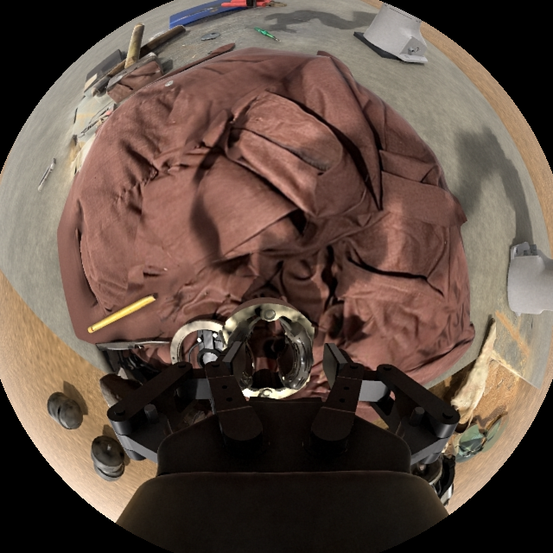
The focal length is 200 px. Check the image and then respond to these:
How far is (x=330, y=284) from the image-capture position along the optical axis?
218mm

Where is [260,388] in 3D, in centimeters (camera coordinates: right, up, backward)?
(-1.5, -10.2, -16.6)

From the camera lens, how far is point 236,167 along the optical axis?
0.20m

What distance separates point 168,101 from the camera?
7.92 inches

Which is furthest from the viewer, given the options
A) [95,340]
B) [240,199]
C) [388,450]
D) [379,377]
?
[95,340]

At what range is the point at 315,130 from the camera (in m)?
0.20

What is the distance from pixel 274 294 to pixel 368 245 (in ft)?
0.39

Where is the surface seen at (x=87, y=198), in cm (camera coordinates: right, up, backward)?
(-31.0, 12.8, -21.3)

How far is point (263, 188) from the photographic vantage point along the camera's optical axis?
0.667ft

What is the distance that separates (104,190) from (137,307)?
19.0 centimetres

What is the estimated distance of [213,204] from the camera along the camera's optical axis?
0.20 m

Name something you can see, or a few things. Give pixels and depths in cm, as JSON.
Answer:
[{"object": "yellow rod", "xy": [140, 304], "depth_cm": 21.8}, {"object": "motor stator", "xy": [270, 385], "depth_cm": 17.1}]

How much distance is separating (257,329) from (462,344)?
0.34 meters

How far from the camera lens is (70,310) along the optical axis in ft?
0.78

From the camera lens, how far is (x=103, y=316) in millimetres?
234

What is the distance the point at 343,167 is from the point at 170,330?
291mm

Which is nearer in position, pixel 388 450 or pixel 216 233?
pixel 388 450

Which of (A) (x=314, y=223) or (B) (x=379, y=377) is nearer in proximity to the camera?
(B) (x=379, y=377)
